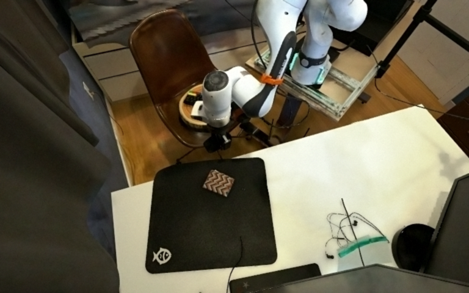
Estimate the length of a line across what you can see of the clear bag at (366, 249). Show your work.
Physical size ≈ 18.5 cm
Edge pixels: (339, 255), (388, 246)
Apparent size = √((388 - 339)² + (255 - 246)²) = 50 px
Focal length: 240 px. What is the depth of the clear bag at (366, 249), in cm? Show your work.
Distance = focal length × physical size / apparent size = 240 × 18.5 / 50 = 88.8 cm
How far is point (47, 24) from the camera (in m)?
0.971
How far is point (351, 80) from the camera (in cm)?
118.1
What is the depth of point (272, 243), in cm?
84.0
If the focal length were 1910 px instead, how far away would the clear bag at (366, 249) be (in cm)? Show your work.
Distance = focal length × physical size / apparent size = 1910 × 18.5 / 50 = 706.7 cm
